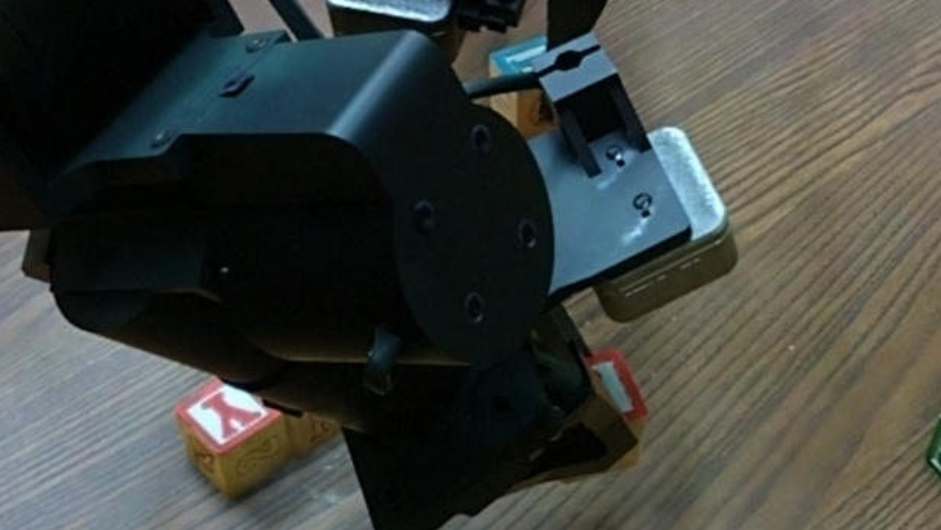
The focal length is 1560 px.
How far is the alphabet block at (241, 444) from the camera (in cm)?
60.7
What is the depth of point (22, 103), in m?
0.330
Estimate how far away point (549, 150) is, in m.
0.443
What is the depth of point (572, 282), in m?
0.421
